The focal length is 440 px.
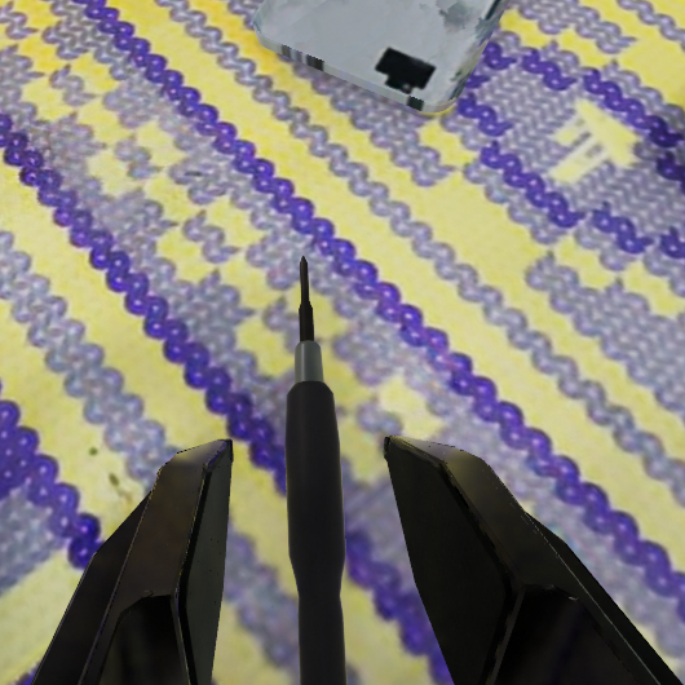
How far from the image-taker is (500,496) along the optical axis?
0.064 metres

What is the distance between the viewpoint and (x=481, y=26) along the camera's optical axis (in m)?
0.184

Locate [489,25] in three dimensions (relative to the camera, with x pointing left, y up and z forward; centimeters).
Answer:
(-4.6, 10.6, 18.3)

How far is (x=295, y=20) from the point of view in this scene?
0.174 m

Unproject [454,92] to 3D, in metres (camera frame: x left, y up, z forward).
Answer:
(-0.032, 0.078, 0.168)

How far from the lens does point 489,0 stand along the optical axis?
0.624ft

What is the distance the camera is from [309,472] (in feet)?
0.320

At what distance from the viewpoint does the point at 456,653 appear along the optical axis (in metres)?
0.062

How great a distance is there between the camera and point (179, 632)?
0.143 ft

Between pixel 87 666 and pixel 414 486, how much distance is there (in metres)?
0.060

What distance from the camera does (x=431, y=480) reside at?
0.073 meters
